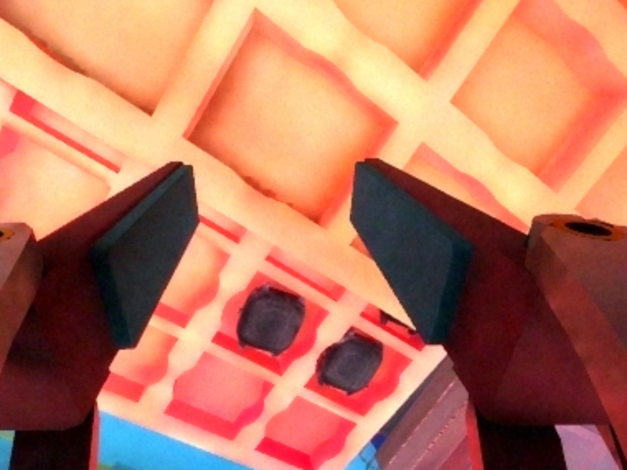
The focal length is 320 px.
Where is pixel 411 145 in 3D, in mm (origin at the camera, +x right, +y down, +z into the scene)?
(42, -41, 164)

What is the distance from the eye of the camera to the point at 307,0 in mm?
138

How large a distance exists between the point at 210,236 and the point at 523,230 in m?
0.173

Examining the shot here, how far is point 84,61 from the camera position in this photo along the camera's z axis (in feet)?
0.441

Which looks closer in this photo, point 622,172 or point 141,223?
point 141,223

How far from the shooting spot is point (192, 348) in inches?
7.97

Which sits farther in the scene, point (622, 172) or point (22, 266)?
point (622, 172)

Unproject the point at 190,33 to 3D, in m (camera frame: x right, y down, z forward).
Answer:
(-0.058, -0.090, 0.144)

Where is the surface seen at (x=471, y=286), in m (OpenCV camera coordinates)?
(0.022, 0.008, 0.051)

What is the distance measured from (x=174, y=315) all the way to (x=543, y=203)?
223 mm

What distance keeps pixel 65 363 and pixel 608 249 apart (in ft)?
0.202

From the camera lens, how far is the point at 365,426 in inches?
10.01

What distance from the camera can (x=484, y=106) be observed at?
0.624ft

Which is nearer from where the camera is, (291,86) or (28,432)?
(28,432)

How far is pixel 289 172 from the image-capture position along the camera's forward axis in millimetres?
169

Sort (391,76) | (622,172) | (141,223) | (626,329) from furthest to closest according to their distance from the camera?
(622,172)
(391,76)
(141,223)
(626,329)

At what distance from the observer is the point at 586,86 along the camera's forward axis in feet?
0.666

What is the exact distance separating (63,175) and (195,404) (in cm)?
18.8

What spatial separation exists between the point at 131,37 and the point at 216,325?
16.3cm

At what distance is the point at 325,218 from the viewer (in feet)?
0.564

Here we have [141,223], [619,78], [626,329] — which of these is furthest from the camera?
[619,78]

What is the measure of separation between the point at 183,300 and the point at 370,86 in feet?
0.559

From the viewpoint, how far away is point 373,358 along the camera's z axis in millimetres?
244
